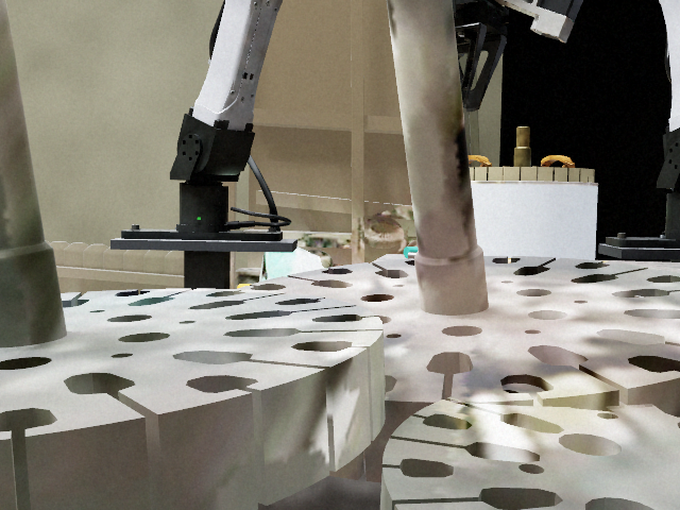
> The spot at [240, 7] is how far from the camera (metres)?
0.984
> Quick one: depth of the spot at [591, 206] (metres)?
0.723
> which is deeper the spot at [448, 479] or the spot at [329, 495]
spot at [329, 495]
